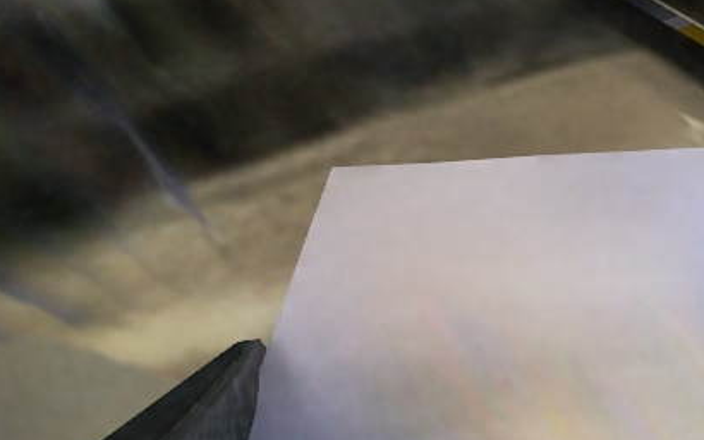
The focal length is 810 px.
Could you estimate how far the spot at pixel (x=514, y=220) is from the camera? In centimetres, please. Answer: 11.3cm.
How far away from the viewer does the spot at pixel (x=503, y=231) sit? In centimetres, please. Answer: 11.2cm.
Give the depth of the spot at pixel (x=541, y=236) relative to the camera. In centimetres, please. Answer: 10.9cm.
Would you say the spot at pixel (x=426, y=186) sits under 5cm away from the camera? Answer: Nope.
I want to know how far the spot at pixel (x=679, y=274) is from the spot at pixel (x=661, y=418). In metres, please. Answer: 0.023m.
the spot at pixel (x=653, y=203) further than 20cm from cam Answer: Nope.
